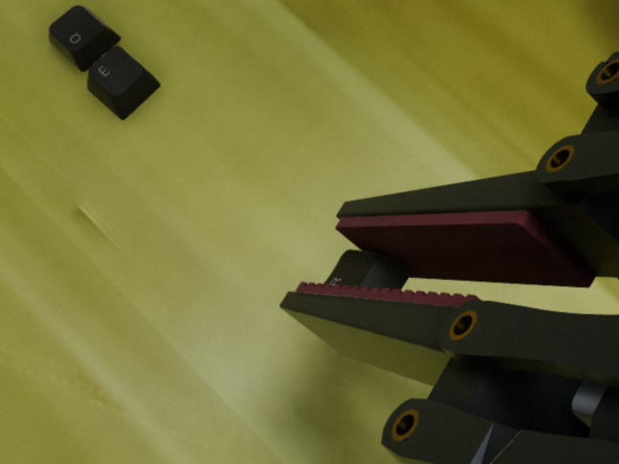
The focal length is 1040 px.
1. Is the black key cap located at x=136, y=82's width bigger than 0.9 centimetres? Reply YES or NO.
YES
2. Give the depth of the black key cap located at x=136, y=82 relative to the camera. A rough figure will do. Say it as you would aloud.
thirty-three centimetres
